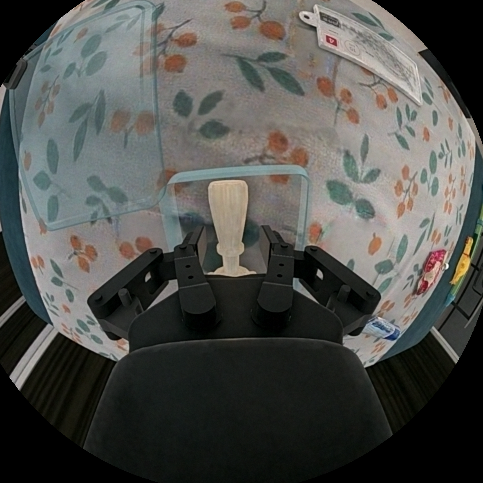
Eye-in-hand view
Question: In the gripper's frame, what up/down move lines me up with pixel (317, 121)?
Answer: 11cm up.

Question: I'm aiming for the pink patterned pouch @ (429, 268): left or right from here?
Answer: Right.

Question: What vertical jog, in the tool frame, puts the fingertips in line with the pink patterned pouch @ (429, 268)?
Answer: 8cm down.

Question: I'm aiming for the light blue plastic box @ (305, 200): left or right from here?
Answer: Right.

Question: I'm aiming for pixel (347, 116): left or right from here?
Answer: Right.

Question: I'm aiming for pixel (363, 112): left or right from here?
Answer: Right.

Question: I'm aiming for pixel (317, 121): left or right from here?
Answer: Right.

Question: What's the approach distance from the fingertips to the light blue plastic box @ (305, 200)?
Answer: 2cm.

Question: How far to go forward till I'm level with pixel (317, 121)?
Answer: 2cm.

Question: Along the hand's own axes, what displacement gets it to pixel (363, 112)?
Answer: 14cm right / 13cm up / 2cm forward.

